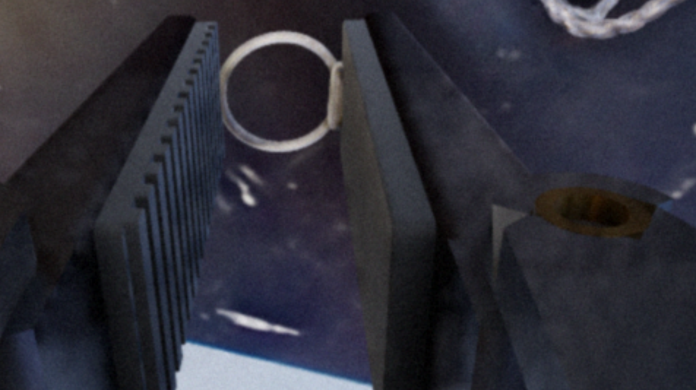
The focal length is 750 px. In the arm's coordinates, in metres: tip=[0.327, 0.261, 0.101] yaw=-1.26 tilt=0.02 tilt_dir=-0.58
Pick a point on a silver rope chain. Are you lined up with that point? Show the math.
Silver rope chain: pixel (585, 19)
Where the gripper would land: (281, 34)
Offset right in the image ≈ 0.052 m
Offset up in the image ≈ 0.005 m
Image right, in the arm's axes = (cos(yaw), sin(yaw)) = (cos(-1.26), sin(-1.26)) = (0.306, -0.952)
Image up, in the arm's axes = (-sin(yaw), cos(yaw)) = (0.952, 0.306)
Move = offset right · image right + offset up · image up = 0.052 · (0.306, -0.952) + 0.005 · (0.952, 0.306) = (0.021, -0.048) m
Goal = tip + move = (0.327, 0.261) + (0.021, -0.048) = (0.348, 0.213) m
Distance to move = √(0.021² + (-0.048)²) = 0.052 m
Lined up (within 0.02 m)? 0.052 ≥ 0.02, so no
